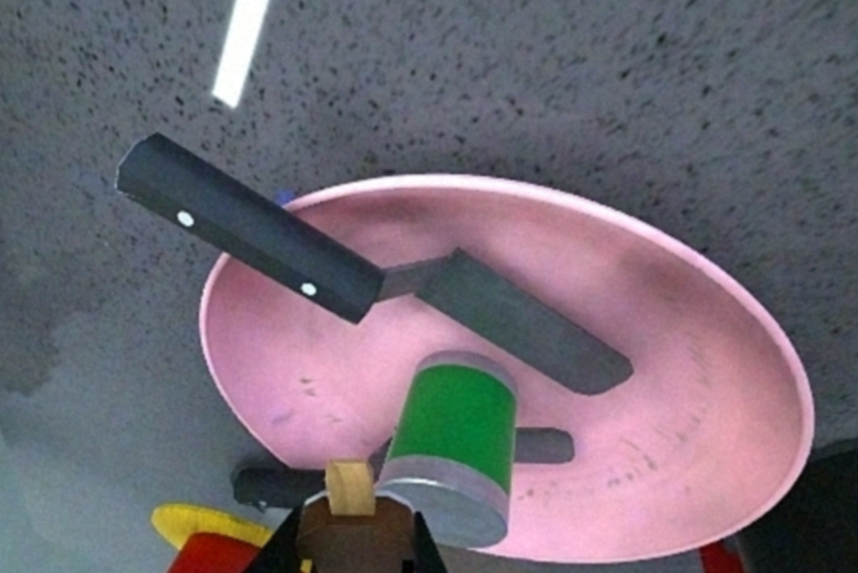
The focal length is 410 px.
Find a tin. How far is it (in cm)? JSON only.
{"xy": [447, 476], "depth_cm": 13.2}
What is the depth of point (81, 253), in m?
0.217
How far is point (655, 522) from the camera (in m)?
0.188
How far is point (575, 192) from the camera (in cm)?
13.0
